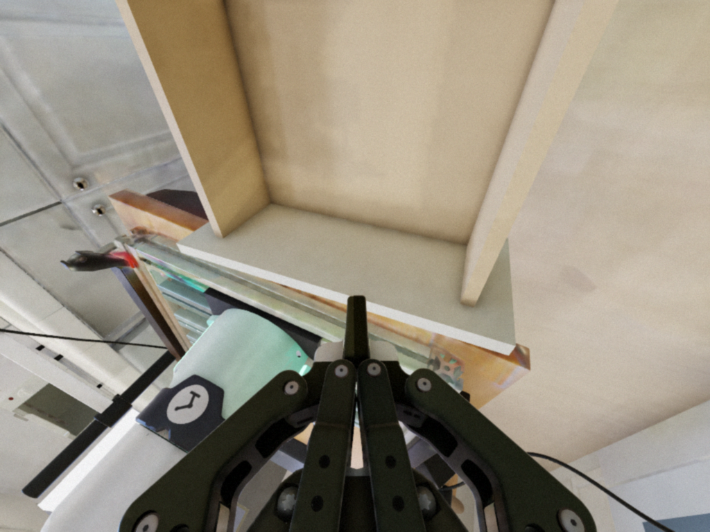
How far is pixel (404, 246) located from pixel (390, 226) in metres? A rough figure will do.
0.04 meters

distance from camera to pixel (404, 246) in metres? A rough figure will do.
0.28 meters

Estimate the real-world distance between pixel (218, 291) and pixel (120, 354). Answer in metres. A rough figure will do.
0.85 meters

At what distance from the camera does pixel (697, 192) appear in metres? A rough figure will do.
0.73 meters

